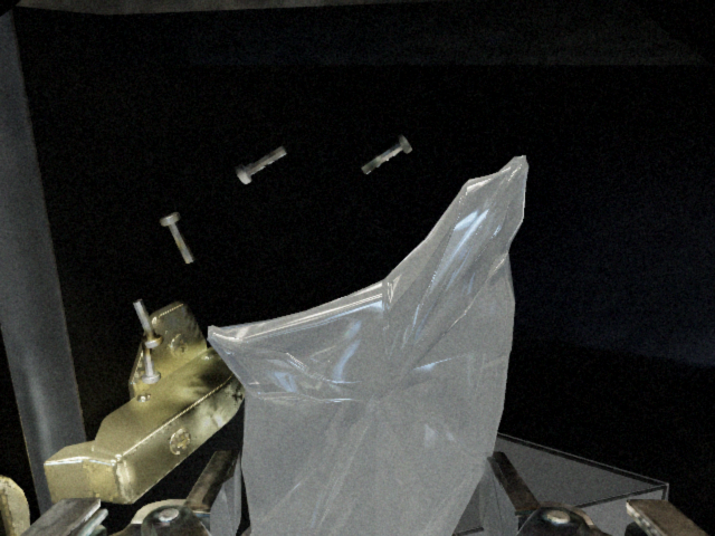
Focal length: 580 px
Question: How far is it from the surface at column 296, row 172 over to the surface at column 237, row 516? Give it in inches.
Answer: Approximately 5.6 inches.

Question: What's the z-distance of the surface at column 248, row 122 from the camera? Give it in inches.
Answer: Approximately 8.4 inches.

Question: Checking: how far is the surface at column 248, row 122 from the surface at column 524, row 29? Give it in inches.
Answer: Approximately 5.0 inches.

